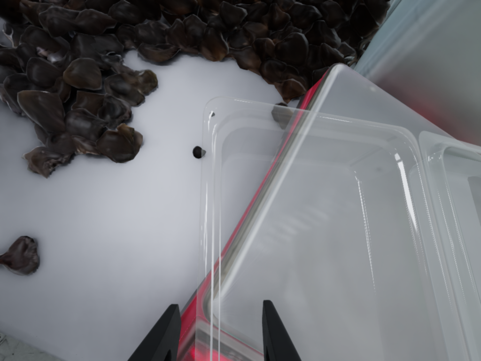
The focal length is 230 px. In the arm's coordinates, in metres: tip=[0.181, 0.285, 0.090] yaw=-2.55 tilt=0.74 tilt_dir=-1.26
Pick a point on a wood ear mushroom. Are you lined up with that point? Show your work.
Wood ear mushroom: at (25, 255)
Going straight down, the gripper lands at: (219, 309)
Gap right in the picture: about -0.142 m
Gap up in the picture: about 0.017 m
Picture right, in the arm's axes = (cos(yaw), sin(yaw)) = (cos(-2.55), sin(-2.55)) = (-0.830, -0.558)
Picture up, in the arm's axes = (-sin(yaw), cos(yaw)) = (0.558, -0.830)
Move = gap right * picture right + gap up * picture up = -0.142 * (-0.830, -0.558) + 0.017 * (0.558, -0.830) = (0.127, 0.065) m
Target = tip + move = (0.181, 0.285) + (0.127, 0.065) = (0.308, 0.350) m
Distance to move = sqrt(0.127^2 + 0.065^2) = 0.143 m
Lined up (within 0.02 m)? 0.143 >= 0.02, so no
